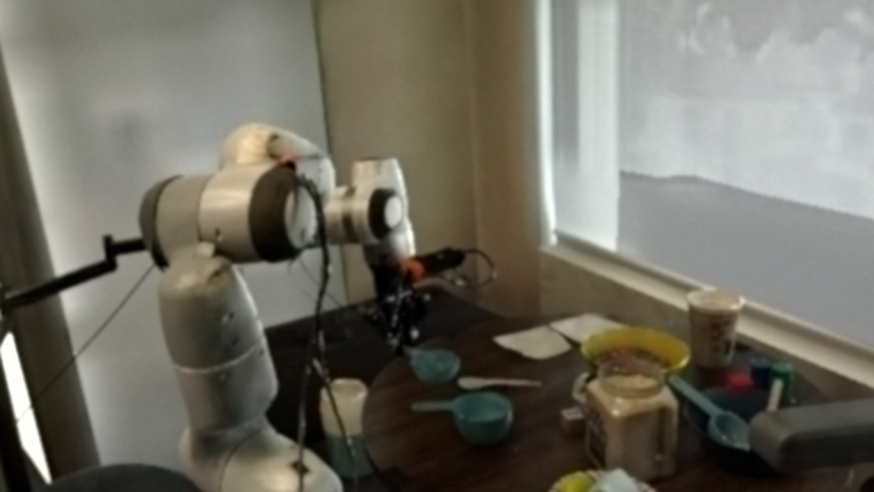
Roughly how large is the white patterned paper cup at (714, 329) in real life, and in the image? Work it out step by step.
Physical size ≈ 14.6 cm
Opposite edges: (714, 288), (714, 368)
Size in the image = 368 − 288 = 80 px
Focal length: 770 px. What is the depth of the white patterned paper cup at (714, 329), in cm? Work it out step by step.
Distance from the camera = focal length × physical size / size in the image = 770 × 14.6 / 80 = 140.5 cm
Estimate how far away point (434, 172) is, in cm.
285.6
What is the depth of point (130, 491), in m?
2.286
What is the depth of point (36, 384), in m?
2.486
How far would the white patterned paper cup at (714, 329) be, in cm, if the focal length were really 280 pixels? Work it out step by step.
Distance from the camera = focal length × physical size / size in the image = 280 × 14.6 / 80 = 51.1 cm
